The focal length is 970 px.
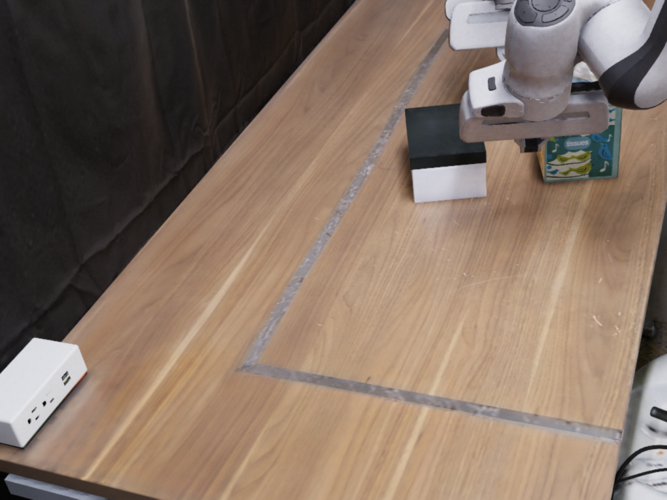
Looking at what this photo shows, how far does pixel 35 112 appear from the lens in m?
1.20

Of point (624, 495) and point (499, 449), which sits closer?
point (499, 449)

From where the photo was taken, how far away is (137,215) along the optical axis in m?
1.46

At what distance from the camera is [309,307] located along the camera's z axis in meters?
1.31

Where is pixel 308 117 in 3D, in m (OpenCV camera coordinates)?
(-0.046, -0.241, 1.761)

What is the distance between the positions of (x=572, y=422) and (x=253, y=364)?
1.309ft

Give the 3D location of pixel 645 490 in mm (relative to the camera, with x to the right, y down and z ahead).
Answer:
(522, 403, 1621)

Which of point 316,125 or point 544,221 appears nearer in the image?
point 544,221

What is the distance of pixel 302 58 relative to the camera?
6.518 feet

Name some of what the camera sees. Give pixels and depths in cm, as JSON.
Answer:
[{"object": "white power outlet box", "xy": [21, 411], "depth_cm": 114.3}]

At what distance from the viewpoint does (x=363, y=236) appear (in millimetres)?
1434

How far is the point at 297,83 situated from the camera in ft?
6.18

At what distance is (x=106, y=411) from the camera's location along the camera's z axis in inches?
47.03

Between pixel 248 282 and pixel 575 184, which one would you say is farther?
pixel 575 184

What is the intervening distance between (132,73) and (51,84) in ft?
0.60

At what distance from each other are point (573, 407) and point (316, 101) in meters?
0.89

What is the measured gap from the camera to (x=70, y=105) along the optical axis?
126.7 centimetres

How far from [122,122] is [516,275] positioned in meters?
0.59
